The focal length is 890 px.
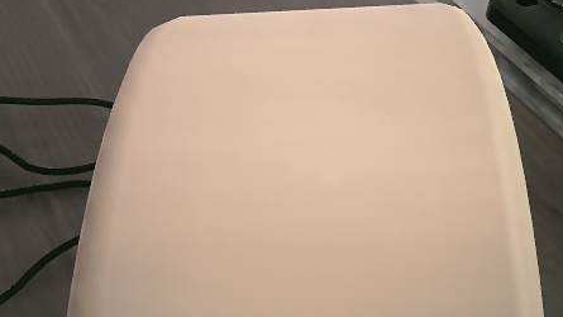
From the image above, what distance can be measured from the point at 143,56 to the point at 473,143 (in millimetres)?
38

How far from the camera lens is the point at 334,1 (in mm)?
392

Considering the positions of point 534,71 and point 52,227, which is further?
point 534,71

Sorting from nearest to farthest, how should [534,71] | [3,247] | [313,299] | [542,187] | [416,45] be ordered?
[313,299]
[416,45]
[3,247]
[542,187]
[534,71]

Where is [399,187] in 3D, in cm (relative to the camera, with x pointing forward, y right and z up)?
(7.8, 1.0, -0.2)

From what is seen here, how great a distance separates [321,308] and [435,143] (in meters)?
0.02

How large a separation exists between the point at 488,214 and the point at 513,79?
0.30 meters

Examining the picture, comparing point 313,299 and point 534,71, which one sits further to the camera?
point 534,71

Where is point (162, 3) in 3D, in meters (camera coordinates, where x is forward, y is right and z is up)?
(0.372, -0.050, 0.065)

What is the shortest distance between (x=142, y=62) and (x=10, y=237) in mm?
178

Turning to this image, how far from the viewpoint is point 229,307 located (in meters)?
0.07

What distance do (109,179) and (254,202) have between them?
14 millimetres

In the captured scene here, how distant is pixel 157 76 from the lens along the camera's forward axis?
9.1 cm

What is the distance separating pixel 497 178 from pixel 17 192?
21.1cm

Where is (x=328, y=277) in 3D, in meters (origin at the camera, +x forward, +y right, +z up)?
(0.074, 0.004, -0.010)

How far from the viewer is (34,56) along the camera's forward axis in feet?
1.08

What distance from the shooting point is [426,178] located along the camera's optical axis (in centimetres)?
7.8

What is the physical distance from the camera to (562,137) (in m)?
0.34

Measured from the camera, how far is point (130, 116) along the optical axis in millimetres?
87

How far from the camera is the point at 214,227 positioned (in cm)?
7.7

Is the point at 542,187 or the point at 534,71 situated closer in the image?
the point at 542,187

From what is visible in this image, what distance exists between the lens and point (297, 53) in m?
0.09

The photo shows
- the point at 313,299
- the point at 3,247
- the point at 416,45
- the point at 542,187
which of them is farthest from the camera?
the point at 542,187
